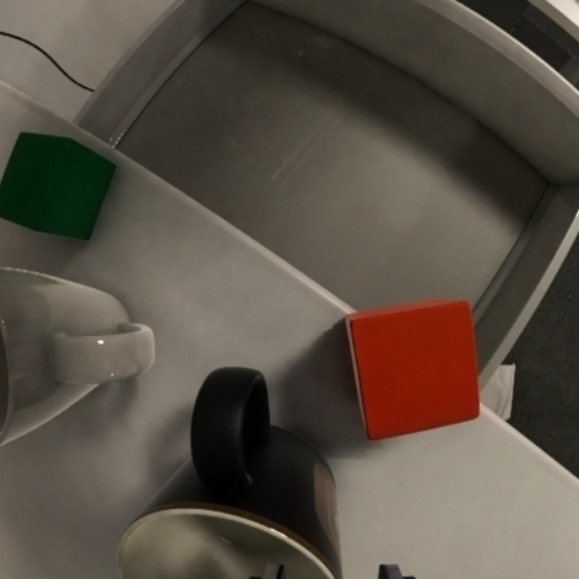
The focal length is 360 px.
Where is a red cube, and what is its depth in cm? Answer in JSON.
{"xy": [432, 369], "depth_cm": 13.5}
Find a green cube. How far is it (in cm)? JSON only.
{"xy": [50, 173], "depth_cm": 12.5}
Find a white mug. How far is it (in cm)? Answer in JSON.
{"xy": [6, 345], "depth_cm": 8.1}
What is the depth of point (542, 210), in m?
0.36
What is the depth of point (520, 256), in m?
0.36
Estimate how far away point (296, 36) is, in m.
0.34
